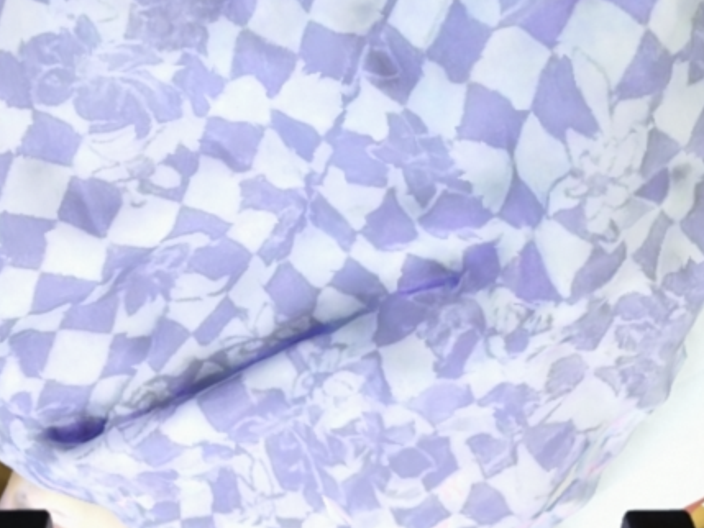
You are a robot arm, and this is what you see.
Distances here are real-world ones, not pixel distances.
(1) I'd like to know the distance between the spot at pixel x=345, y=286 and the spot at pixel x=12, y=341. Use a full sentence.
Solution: As the crow flies, the spot at pixel x=345, y=286 to the spot at pixel x=12, y=341 is 93 mm.
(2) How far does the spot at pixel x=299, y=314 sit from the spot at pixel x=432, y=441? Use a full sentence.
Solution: Between the spot at pixel x=432, y=441 and the spot at pixel x=299, y=314, the distance is 51 mm.
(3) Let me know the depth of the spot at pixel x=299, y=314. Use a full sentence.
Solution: The distance between the lens and the spot at pixel x=299, y=314 is 346 mm.
